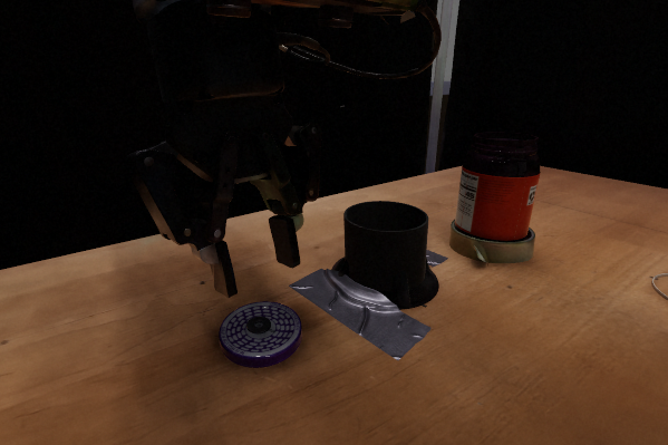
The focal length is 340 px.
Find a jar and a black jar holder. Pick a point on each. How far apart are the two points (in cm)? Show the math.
Jar: pixel (492, 162), depth ≈ 33.9 cm
Black jar holder: pixel (403, 281), depth ≈ 29.7 cm
Gap across the image ≈ 15.0 cm
Depth gap = 33.9 - 29.7 = 4.2 cm
Distance = √(gap across the image² + depth gap²) = √(15.0² + 4.2²) = 15.6 cm
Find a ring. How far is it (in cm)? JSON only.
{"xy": [494, 250], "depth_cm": 35.4}
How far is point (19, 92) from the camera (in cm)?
53.9
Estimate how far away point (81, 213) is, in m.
0.64
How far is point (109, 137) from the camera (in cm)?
62.1
